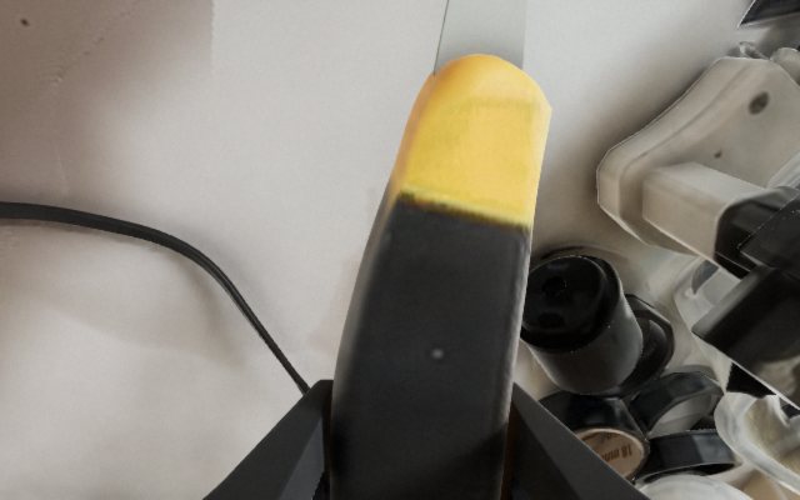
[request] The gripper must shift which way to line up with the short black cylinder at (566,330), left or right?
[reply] right
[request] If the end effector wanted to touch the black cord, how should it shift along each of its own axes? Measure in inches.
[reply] left 4.0in / up 0.8in / forward 1.9in
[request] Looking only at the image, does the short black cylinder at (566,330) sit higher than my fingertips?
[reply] yes
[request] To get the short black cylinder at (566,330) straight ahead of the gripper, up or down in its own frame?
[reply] down
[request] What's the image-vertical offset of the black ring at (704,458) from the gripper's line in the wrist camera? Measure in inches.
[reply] down 2.8in
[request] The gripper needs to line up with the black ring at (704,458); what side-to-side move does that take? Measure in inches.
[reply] right 4.1in
